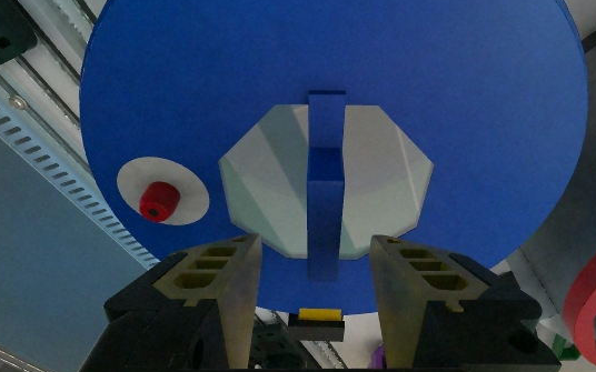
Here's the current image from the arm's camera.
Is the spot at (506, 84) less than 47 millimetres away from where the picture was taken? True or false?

False

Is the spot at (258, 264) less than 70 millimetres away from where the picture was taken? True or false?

False

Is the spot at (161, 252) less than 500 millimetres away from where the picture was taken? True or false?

True

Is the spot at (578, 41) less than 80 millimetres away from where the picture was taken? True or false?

False

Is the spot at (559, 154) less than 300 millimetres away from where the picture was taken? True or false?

True

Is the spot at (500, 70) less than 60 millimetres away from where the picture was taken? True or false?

False

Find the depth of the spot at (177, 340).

64 millimetres

